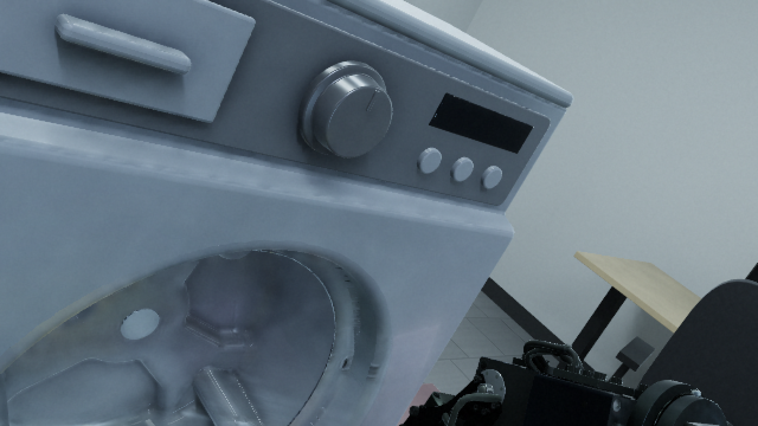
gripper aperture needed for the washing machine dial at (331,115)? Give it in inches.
About 1.9 inches across.
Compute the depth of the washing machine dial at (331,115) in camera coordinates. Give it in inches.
Looks like 12.3 inches.
